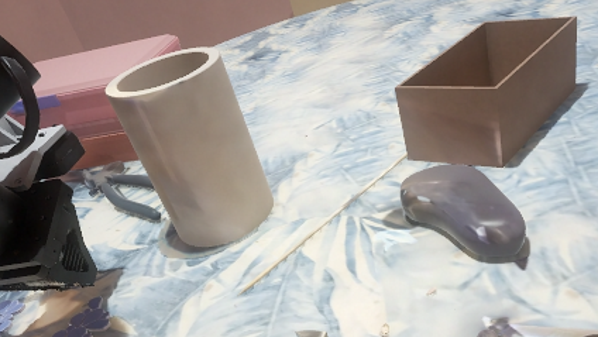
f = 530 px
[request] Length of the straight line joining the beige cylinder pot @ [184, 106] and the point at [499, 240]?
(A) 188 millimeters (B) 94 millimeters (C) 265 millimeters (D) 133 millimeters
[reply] C
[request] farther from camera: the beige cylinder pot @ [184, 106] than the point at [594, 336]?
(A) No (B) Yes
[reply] B
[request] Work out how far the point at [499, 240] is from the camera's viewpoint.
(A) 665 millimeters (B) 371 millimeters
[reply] B
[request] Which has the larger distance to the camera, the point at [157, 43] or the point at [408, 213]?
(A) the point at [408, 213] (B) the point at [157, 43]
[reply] B
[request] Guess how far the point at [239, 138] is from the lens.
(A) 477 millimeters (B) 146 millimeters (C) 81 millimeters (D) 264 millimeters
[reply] A
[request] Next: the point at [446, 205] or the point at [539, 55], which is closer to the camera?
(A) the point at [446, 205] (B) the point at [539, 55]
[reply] A
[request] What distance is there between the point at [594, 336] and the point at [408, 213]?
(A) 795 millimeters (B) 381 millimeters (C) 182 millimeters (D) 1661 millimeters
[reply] C
